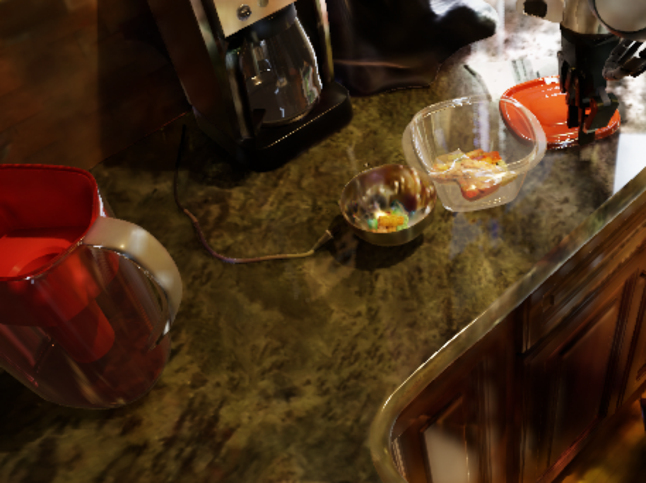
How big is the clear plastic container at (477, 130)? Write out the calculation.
Real span ~ 17.4 cm
Edges: (409, 168), (545, 134)
Span in the image = sqrt((545 - 409)**2 + (168 - 134)**2) = 140 px
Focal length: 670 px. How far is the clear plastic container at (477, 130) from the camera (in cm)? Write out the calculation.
Depth = focal length * real span / span in the image = 670 * 17.4 / 140 = 83.3 cm
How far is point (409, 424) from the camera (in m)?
0.77
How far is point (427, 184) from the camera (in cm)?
84.6
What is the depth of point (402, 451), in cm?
82.6
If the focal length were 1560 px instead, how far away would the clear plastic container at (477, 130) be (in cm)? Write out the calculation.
Depth = focal length * real span / span in the image = 1560 * 17.4 / 140 = 193.9 cm
